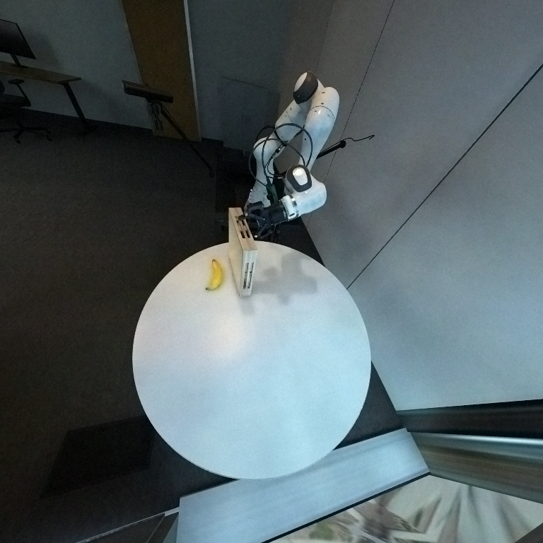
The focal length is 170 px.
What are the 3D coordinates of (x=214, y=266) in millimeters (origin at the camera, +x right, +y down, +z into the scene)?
(-290, -27, 879)

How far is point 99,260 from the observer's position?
1662mm

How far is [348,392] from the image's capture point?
64.6 cm

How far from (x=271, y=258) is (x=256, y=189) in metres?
0.492

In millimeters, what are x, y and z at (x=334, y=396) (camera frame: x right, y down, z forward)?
(230, 457, 629)

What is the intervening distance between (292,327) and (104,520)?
4.112 ft

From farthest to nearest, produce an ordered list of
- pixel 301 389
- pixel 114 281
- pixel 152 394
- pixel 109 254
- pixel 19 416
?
1. pixel 109 254
2. pixel 114 281
3. pixel 19 416
4. pixel 301 389
5. pixel 152 394

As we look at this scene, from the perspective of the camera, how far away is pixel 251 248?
61.7cm

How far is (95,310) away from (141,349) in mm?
1208

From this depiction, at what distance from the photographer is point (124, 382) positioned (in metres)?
1.124

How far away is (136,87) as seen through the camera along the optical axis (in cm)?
63.5

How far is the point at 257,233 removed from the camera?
709 millimetres

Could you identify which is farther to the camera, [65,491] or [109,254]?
[109,254]

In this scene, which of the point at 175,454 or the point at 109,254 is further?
the point at 109,254

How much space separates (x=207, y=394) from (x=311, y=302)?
1.879ft

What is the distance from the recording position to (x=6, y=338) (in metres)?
1.159

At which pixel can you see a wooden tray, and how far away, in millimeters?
[240, 249], 640 millimeters

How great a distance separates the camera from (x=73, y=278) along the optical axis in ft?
4.939
